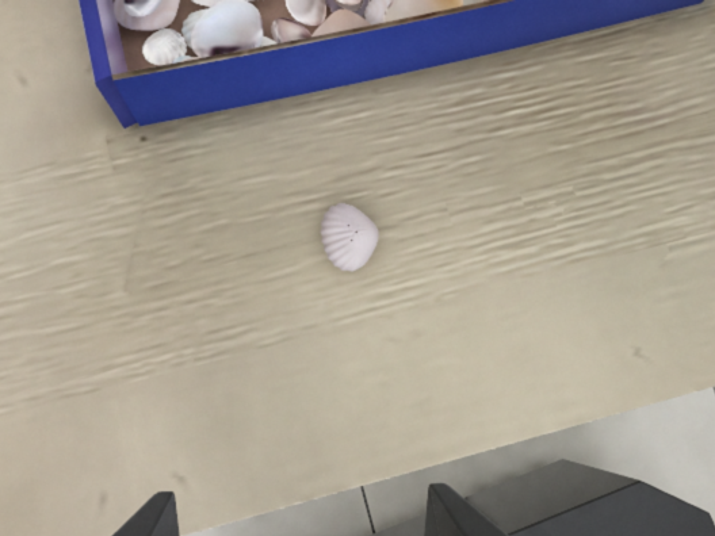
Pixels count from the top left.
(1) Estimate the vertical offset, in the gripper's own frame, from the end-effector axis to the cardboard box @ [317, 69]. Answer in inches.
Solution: up by 2.5 in
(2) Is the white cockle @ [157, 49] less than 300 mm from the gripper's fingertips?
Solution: yes
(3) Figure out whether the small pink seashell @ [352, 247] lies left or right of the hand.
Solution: right
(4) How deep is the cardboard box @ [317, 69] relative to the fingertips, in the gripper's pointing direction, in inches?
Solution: approximately 6.7 in
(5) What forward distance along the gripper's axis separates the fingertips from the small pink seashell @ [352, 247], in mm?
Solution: approximately 144 mm
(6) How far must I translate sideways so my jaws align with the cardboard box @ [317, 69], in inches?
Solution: right by 0.4 in
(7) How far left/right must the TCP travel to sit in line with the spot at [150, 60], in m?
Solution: left by 0.059 m
